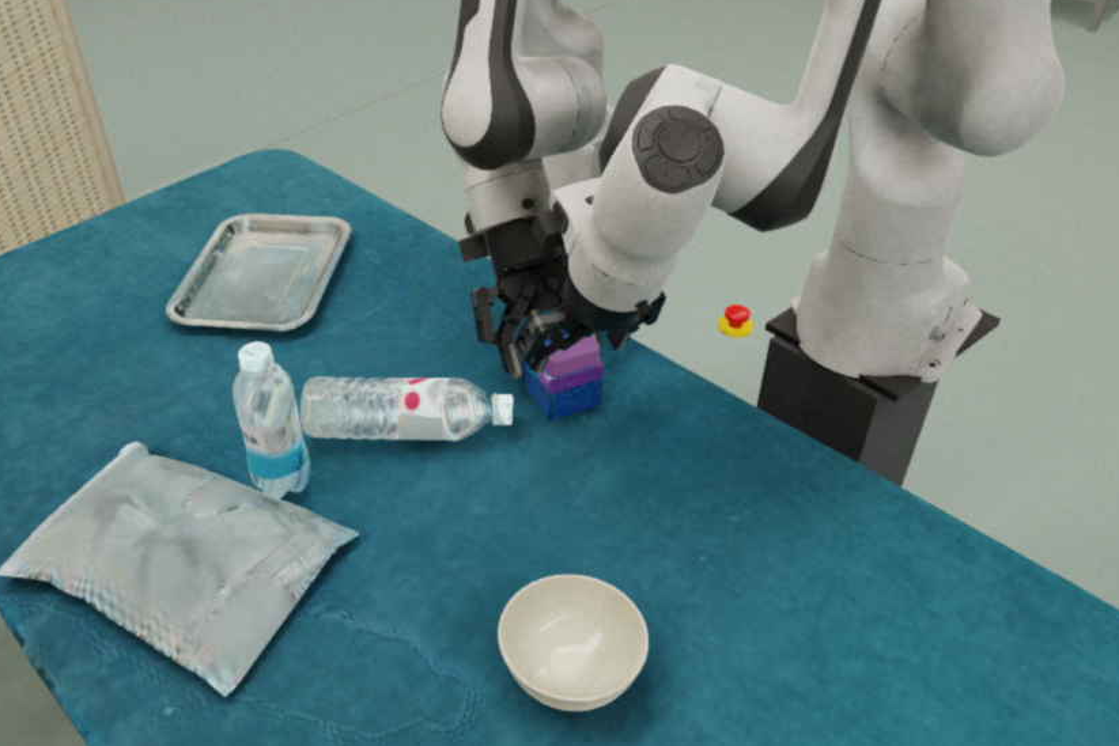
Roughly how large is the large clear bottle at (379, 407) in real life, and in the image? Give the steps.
Real span ~ 19.5 cm
Edges: (300, 407), (492, 409)
Apparent span = sqrt((492 - 300)**2 + (409 - 407)**2) = 192 px
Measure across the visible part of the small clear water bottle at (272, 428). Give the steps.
Real span ~ 5.4 cm
Edges: (243, 435), (300, 423)
Apparent span = sqrt((300 - 243)**2 + (435 - 423)**2) = 58 px
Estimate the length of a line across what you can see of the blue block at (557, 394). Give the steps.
Real span ~ 8.3 cm
Edges: (526, 388), (600, 404)
Apparent span = sqrt((600 - 526)**2 + (404 - 388)**2) = 76 px
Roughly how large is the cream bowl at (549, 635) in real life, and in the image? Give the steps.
Real span ~ 12.0 cm
Edges: (522, 589), (624, 691)
Apparent span = sqrt((624 - 522)**2 + (691 - 589)**2) = 144 px
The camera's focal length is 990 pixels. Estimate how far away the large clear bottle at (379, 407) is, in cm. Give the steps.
Depth = focal length * real span / apparent span = 990 * 19.5 / 192 = 100.5 cm
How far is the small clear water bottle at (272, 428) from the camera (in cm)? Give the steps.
Depth = focal length * real span / apparent span = 990 * 5.4 / 58 = 92.2 cm
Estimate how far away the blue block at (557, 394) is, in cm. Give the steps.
Depth = focal length * real span / apparent span = 990 * 8.3 / 76 = 108.1 cm
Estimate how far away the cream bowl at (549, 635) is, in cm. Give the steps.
Depth = focal length * real span / apparent span = 990 * 12.0 / 144 = 82.5 cm
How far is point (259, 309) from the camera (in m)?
1.240
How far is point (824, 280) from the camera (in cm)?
108.1
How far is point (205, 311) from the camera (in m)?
1.241
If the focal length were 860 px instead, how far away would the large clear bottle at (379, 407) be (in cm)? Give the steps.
Depth = focal length * real span / apparent span = 860 * 19.5 / 192 = 87.3 cm
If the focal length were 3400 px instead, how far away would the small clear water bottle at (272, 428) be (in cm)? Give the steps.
Depth = focal length * real span / apparent span = 3400 * 5.4 / 58 = 316.6 cm
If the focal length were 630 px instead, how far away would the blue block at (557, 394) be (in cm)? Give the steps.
Depth = focal length * real span / apparent span = 630 * 8.3 / 76 = 68.8 cm
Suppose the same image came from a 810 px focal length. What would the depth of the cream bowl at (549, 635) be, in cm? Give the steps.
Depth = focal length * real span / apparent span = 810 * 12.0 / 144 = 67.5 cm
